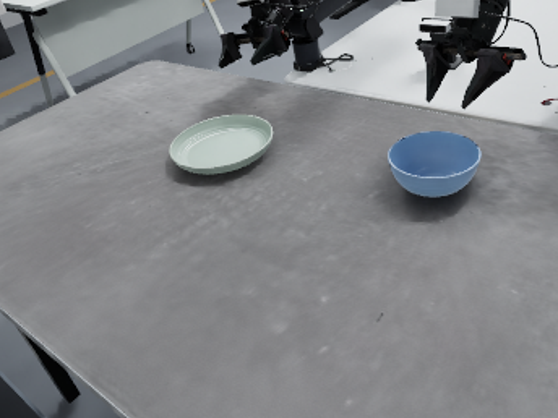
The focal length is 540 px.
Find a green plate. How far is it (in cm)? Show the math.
Position in the image: (221, 135)
Edges: (170, 154), (272, 134)
Size in pixels = sqrt((272 - 170)^2 + (154 - 134)^2) = 104 px
Physical size: about 19.7 cm
Depth = focal length * physical size / size in pixels = 540 * 19.7 / 104 = 102.3 cm
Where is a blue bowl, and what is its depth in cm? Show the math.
Position in the image: (458, 159)
Edges: (389, 164), (478, 164)
Size in pixels = 478 - 389 = 89 px
Physical size: about 13.2 cm
Depth = focal length * physical size / size in pixels = 540 * 13.2 / 89 = 80.1 cm
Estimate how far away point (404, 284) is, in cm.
67.8
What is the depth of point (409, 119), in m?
1.02
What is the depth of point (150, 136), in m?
1.14
